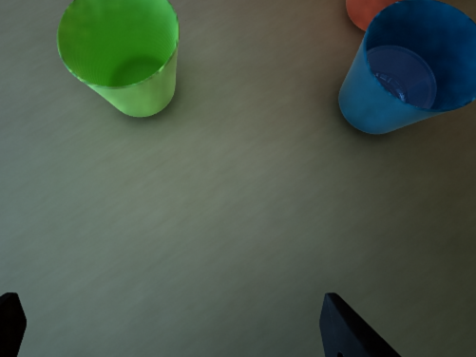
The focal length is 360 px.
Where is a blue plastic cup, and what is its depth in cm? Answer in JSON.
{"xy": [437, 72], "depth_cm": 26.2}
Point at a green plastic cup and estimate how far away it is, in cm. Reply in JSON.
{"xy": [133, 42], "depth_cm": 29.2}
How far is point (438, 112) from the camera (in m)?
0.215
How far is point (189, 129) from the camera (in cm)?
30.2
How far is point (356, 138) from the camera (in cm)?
29.8
